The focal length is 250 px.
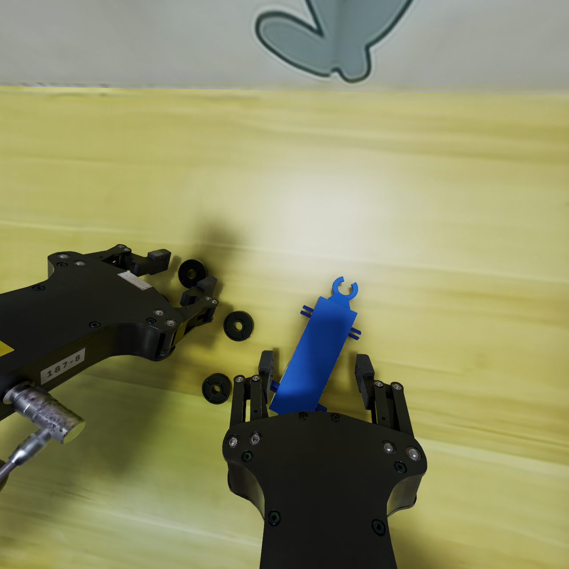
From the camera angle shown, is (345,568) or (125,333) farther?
(125,333)

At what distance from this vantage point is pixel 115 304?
0.134m

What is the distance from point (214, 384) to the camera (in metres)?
0.222

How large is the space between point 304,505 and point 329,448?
24 mm

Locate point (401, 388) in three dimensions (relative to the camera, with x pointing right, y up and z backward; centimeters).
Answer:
(6.9, -6.1, -14.4)

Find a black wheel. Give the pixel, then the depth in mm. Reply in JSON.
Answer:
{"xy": [187, 267], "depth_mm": 222}

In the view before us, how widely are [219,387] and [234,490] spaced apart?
0.112 meters

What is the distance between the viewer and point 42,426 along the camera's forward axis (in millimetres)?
88

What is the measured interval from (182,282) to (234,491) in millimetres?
162

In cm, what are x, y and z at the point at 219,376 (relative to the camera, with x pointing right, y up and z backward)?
(-5.8, -8.2, -22.1)

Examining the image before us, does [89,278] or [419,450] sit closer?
[419,450]

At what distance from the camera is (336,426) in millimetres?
119

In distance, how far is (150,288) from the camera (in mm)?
157

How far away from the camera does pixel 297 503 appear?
91mm

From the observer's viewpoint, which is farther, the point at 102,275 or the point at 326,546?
the point at 102,275

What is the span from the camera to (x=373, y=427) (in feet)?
0.388

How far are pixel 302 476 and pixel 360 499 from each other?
2.3cm

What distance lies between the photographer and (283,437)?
4.51 inches
